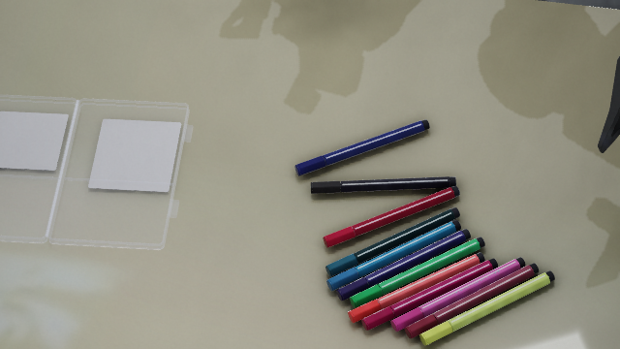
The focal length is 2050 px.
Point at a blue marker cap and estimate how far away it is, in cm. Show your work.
Position in the image: (306, 169)
Edges: (295, 171), (324, 160)
Apparent size = sqrt((324 - 295)**2 + (171 - 160)**2) = 31 px
True size ~ 2.7 cm
Depth = focal length * true size / apparent size = 2050 * 2.7 / 31 = 178.5 cm
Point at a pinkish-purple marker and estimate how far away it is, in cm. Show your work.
Position in the image: (513, 264)
Edges: (422, 312), (524, 260)
Apparent size = sqrt((524 - 422)**2 + (312 - 260)**2) = 114 px
True size ~ 10.2 cm
Depth = focal length * true size / apparent size = 2050 * 10.2 / 114 = 183.4 cm
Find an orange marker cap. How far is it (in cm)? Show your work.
Position in the image: (364, 313)
Edges: (349, 318), (378, 304)
Apparent size = sqrt((378 - 349)**2 + (318 - 304)**2) = 32 px
True size ~ 2.7 cm
Depth = focal length * true size / apparent size = 2050 * 2.7 / 32 = 173.0 cm
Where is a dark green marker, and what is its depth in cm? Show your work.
Position in the image: (402, 237)
Edges: (356, 258), (459, 211)
Apparent size = sqrt((459 - 356)**2 + (258 - 211)**2) = 113 px
True size ~ 10.2 cm
Depth = focal length * true size / apparent size = 2050 * 10.2 / 113 = 185.0 cm
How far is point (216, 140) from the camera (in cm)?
186.3
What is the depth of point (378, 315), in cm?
172.1
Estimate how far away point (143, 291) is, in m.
1.764
